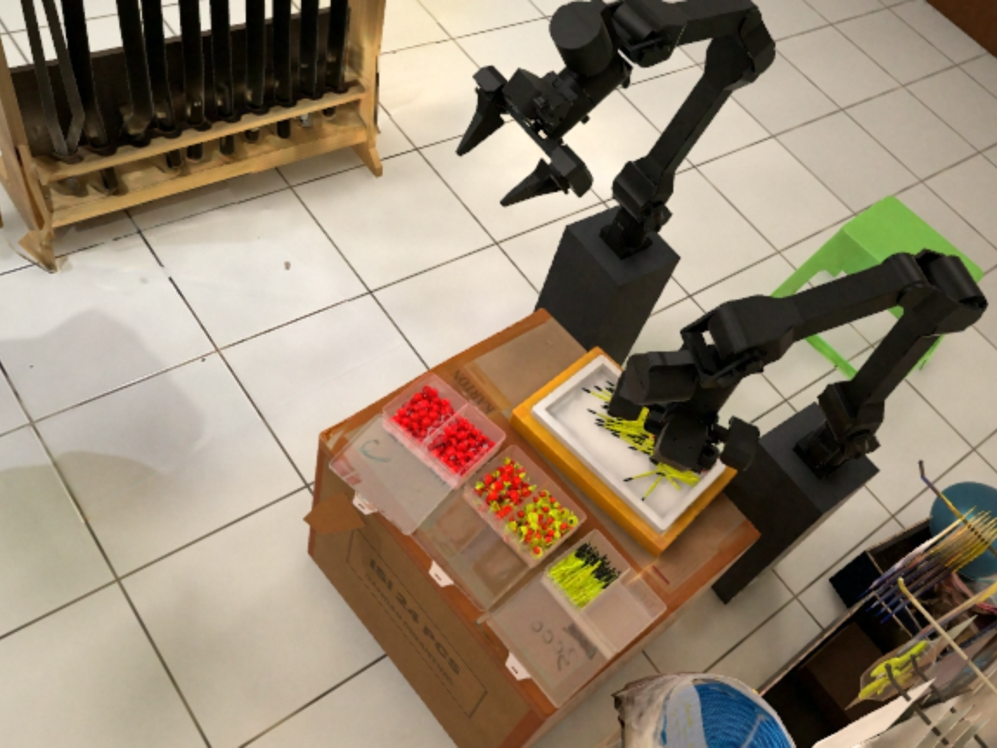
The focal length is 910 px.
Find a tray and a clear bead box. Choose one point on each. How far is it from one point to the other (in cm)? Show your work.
Tray: pixel (577, 447), depth ≈ 118.6 cm
Clear bead box: pixel (392, 468), depth ≈ 112.2 cm
Gap in the image plane ≈ 23.0 cm
Depth gap = 118.6 - 112.2 = 6.4 cm
Straight-line distance = √(gap in the image plane² + depth gap²) = √(23.0² + 6.4²) = 23.9 cm
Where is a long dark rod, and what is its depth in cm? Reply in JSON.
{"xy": [134, 19], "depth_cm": 134.1}
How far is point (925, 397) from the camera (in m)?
1.967
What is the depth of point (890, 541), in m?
1.585
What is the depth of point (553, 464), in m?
1.207
